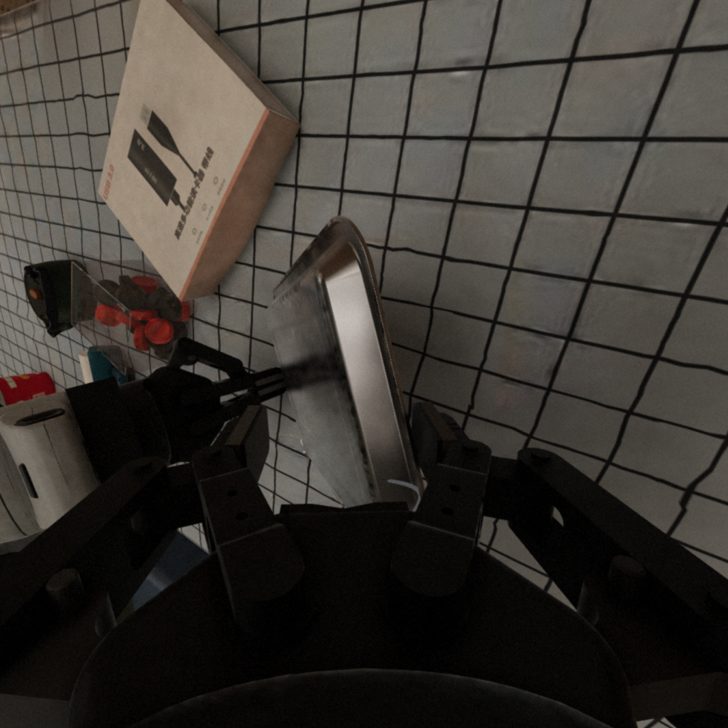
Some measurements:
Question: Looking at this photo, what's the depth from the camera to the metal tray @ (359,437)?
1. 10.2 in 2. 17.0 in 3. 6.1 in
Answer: 3

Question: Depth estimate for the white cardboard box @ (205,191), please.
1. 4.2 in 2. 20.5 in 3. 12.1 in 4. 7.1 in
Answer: 3

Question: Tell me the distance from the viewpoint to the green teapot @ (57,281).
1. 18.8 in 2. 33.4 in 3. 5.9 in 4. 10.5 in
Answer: 1

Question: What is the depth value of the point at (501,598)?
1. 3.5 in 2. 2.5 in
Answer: 2

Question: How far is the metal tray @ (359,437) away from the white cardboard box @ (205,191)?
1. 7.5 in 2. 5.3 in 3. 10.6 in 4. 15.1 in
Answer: 3

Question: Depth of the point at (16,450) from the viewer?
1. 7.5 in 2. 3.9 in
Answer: 1

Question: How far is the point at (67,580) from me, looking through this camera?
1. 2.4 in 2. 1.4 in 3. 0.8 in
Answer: 1

